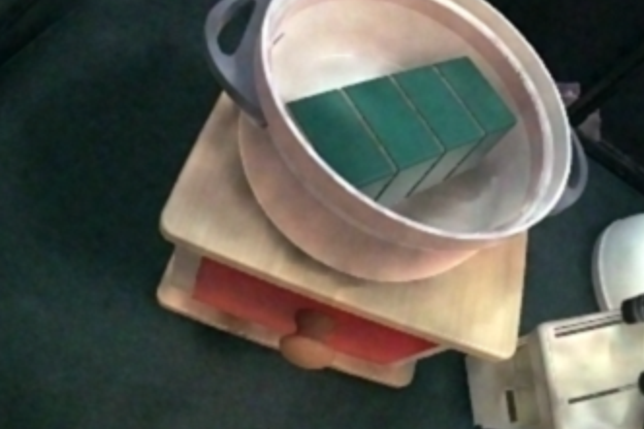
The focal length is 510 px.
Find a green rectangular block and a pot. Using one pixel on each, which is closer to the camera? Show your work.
Green rectangular block: pixel (447, 134), depth ≈ 17.6 cm
Pot: pixel (289, 39), depth ≈ 19.8 cm
Depths: 17.6 < 19.8
Closer: green rectangular block
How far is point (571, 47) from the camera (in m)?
0.392
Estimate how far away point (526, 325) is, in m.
0.342
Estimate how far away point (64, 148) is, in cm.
27.1
